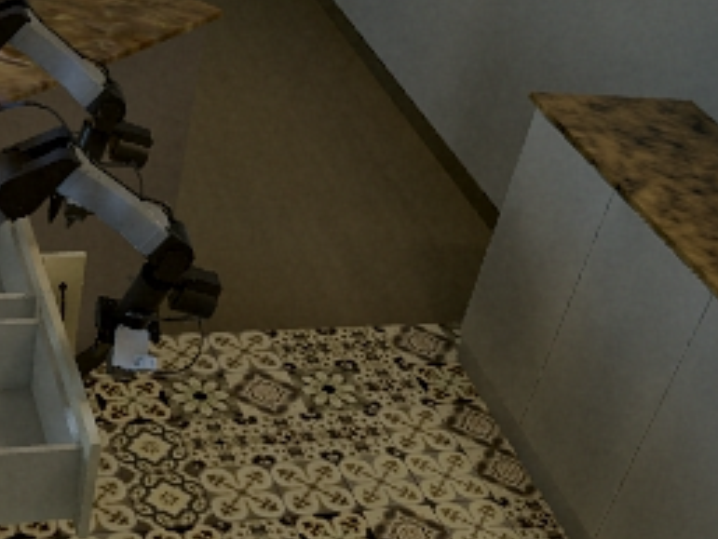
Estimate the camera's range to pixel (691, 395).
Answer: Estimated at 2.90 meters.
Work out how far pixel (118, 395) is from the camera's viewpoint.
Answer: That's 3.42 meters.
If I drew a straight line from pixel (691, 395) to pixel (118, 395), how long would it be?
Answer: Best guess: 1.50 meters.
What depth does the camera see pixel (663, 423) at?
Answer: That's 2.99 meters.
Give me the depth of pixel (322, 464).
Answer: About 3.38 meters from the camera.
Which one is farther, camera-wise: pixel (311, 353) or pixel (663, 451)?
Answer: Pixel (311, 353) is deeper.
